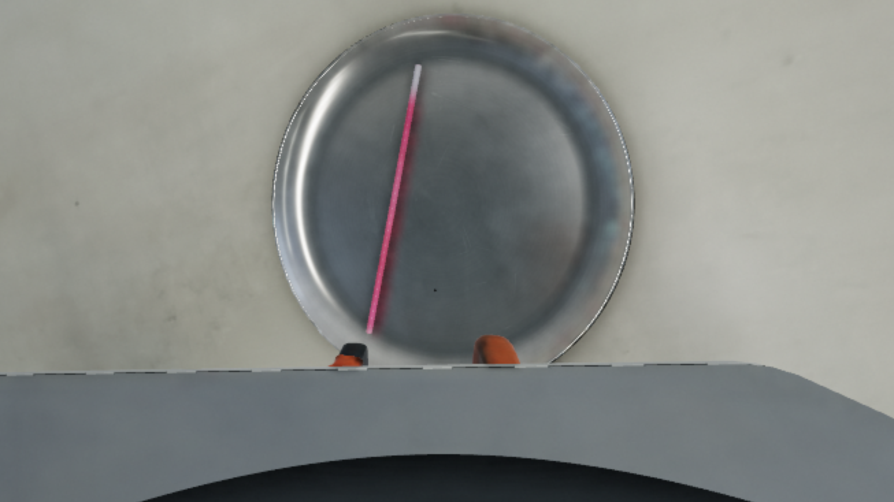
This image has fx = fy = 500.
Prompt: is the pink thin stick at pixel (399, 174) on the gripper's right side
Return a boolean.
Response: false

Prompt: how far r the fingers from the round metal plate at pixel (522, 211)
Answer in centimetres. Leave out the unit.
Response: 21.1

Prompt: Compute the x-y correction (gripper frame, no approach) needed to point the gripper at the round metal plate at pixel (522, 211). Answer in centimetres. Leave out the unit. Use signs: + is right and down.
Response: [6.7, 3.8]

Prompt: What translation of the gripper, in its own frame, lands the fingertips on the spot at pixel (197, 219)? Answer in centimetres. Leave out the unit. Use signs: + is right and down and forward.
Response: [-19.6, 8.3, 28.0]

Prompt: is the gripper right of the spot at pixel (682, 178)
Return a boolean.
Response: false

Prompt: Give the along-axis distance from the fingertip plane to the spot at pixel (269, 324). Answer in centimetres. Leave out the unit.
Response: 22.5

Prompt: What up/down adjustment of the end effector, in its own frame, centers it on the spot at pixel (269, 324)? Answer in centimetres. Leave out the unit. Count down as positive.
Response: 15.3

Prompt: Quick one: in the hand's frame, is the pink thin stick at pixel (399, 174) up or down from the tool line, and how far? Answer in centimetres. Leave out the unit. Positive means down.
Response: 2.3

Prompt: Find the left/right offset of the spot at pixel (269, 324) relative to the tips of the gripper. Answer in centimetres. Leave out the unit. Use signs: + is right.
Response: -12.8

